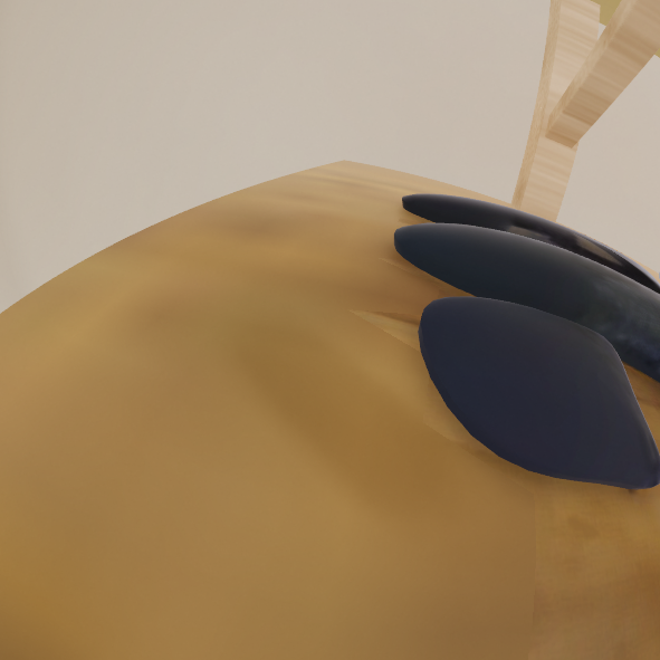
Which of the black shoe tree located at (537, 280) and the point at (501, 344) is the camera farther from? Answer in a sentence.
The black shoe tree located at (537, 280) is deeper.

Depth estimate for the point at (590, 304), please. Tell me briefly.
Roughly 8.1 cm from the viewpoint.

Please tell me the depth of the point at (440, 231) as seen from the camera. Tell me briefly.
11.3 cm from the camera.

